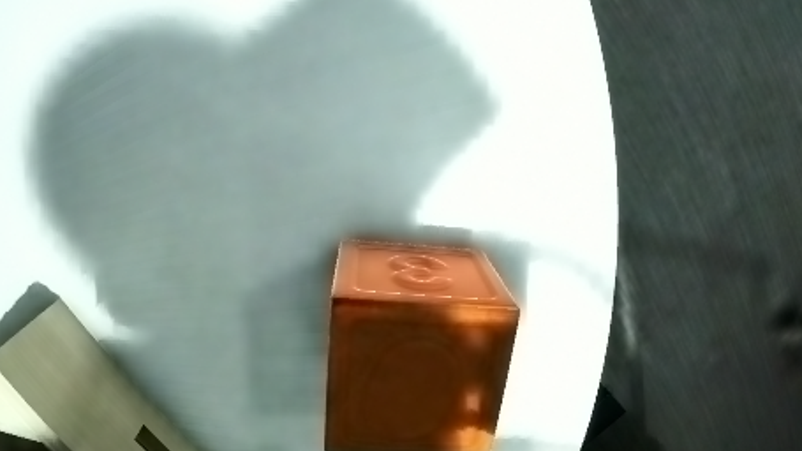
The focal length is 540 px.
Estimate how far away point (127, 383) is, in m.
0.21
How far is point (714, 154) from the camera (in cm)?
90.7
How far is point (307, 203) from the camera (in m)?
0.19
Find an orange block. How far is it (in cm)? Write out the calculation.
Location: (415, 374)
Opposite edges: (328, 346), (511, 358)
Apparent span = sqrt((511 - 328)^2 + (358 - 346)^2) = 183 px
Actual span: about 5.2 cm
Depth = focal length * actual span / apparent span = 540 * 5.2 / 183 = 15.3 cm
